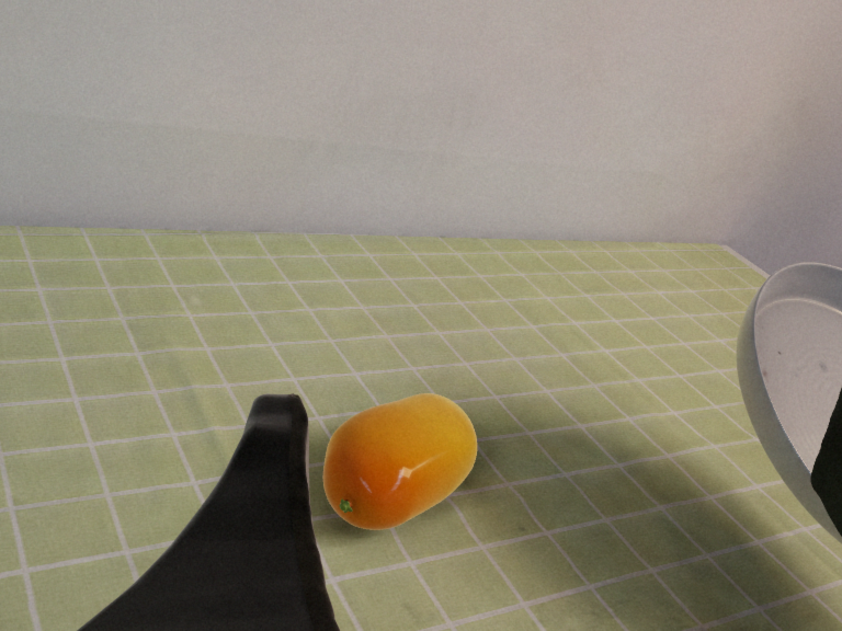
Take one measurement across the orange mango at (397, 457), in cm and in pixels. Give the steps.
Actual size: about 6.2 cm
Endpoints: (372, 407), (424, 511)
Size in the image = sqrt((424 - 372)^2 + (511 - 407)^2) = 116 px
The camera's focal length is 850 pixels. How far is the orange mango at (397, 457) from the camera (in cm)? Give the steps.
Depth = focal length * actual size / size in the image = 850 * 6.2 / 116 = 45.4 cm
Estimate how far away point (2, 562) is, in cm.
39.0
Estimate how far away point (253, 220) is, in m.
0.72
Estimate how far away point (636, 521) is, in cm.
52.1
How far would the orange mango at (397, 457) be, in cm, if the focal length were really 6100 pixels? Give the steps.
Depth = focal length * actual size / size in the image = 6100 * 6.2 / 116 = 326.0 cm
